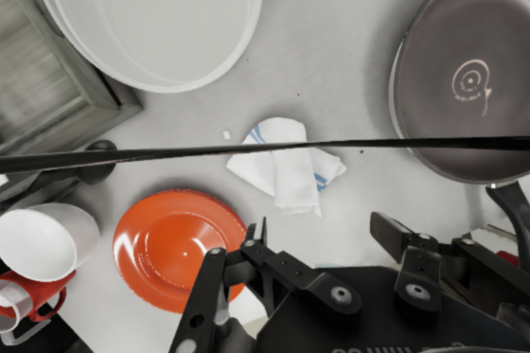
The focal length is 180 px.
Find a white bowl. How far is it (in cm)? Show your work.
Pixel: (69, 233)
Endpoints: (39, 204), (55, 281)
Size in the image = sqrt((55 - 39)**2 + (281 - 204)**2) = 79 px
Real size ~ 13.0 cm
Distance from the camera = focal length * real size / size in the image = 180 * 13.0 / 79 = 29.6 cm
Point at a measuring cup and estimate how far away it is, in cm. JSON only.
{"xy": [9, 288], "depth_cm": 29.6}
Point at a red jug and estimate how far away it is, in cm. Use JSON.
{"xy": [51, 288], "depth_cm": 33.5}
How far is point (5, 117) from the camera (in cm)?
26.9
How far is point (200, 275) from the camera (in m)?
0.085
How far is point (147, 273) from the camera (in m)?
0.358
